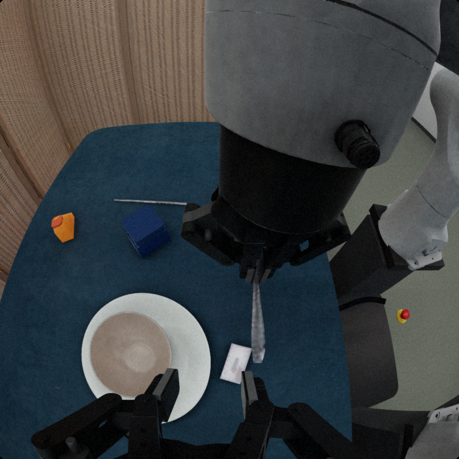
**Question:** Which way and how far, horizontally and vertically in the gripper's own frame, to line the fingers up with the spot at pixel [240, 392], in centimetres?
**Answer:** right by 2.9 centimetres; down by 11.6 centimetres

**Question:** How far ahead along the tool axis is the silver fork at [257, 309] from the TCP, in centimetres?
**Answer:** 7.4 centimetres

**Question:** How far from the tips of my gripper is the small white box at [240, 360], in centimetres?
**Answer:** 18.0 centimetres

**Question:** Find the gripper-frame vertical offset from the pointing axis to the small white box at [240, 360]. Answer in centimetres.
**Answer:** down by 6.6 centimetres

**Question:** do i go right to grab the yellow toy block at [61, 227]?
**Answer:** no

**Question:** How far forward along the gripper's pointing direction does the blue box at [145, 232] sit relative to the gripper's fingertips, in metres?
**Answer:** 0.218 metres

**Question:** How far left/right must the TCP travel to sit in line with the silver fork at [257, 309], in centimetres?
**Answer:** right by 4.1 centimetres

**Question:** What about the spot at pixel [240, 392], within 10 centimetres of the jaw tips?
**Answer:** no

